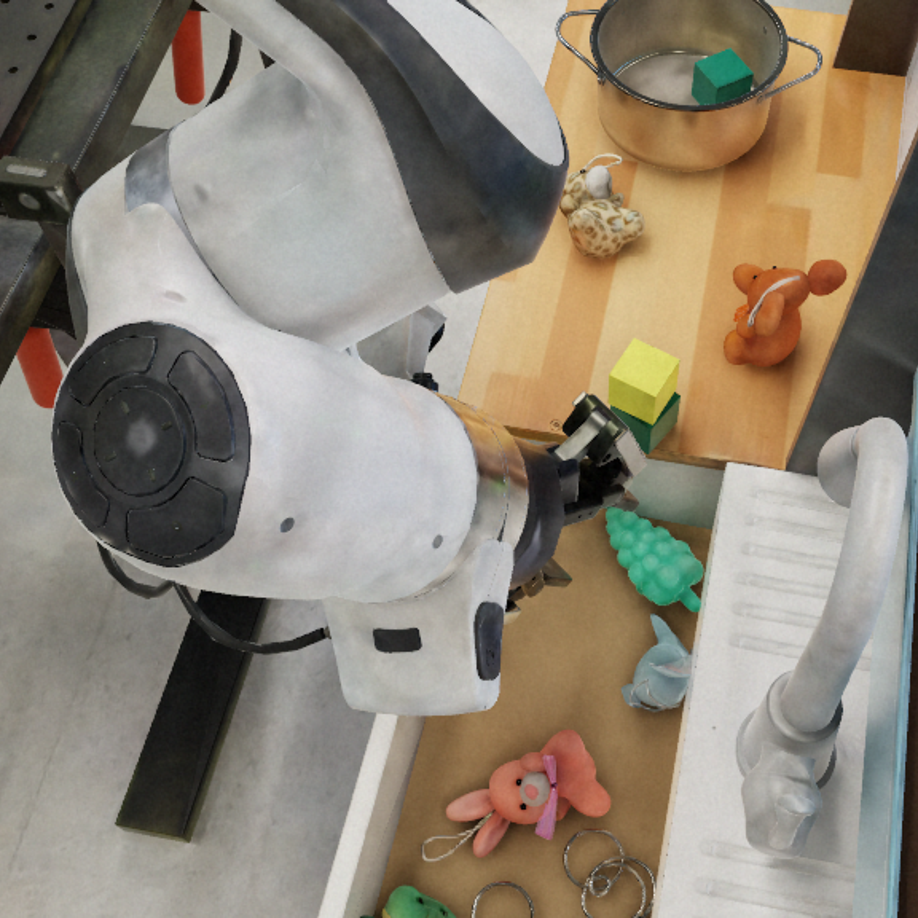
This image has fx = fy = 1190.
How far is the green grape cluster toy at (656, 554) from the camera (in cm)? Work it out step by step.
True size ≈ 4.1 cm
Opposite edges: (637, 590), (668, 532)
Size in pixels = √((668 - 637)² + (590 - 532)²) = 66 px
Depth = focal length × true size / size in pixels = 1190 × 4.1 / 66 = 73.9 cm
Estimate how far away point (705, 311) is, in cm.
74.1
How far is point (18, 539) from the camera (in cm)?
128.3
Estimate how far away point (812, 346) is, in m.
0.73
